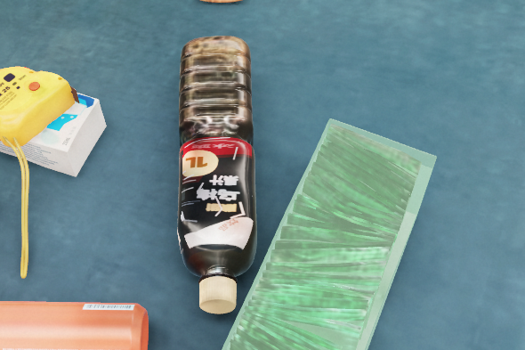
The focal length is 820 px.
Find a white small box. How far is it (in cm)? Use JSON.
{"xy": [76, 134], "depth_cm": 73.9}
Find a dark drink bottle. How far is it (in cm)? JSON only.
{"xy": [217, 90], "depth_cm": 74.4}
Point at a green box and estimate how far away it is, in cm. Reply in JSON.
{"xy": [378, 205], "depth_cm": 65.3}
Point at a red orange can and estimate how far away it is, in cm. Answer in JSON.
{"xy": [44, 341], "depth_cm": 62.3}
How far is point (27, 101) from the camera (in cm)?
71.3
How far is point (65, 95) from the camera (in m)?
0.736
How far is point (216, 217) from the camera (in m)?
0.672
